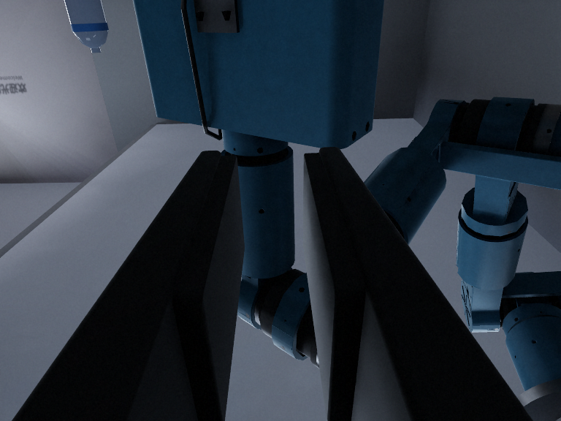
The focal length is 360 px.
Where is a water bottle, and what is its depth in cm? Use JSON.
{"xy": [82, 22], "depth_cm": 154.6}
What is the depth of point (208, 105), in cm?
21.2
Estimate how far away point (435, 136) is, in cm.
38.5
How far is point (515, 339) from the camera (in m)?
0.549
